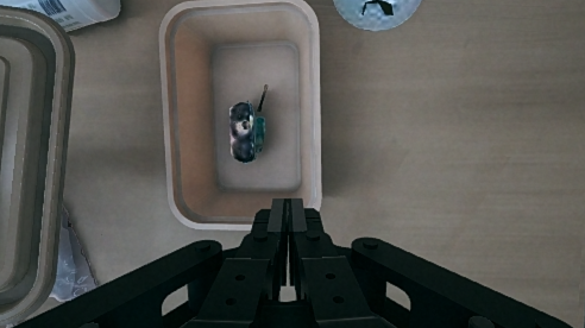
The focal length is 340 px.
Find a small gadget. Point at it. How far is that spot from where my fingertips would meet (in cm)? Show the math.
Where the fingertips would meet: at (287, 224), depth ≈ 15.2 cm
Small gadget: at (245, 146), depth ≈ 27.2 cm
Ahead = object depth − fingertip depth = 27.2 − 15.2 = 12.0 cm
Right of the fingertips ≈ -3.6 cm
Down from the fingertips ≈ -3.7 cm
Distance = √(ahead² + right² + down²) = √(12.0² + (-3.6)² + (-3.7)²) = 13.1 cm
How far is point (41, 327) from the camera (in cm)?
7.4
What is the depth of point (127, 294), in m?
0.085
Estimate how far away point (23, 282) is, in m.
0.193
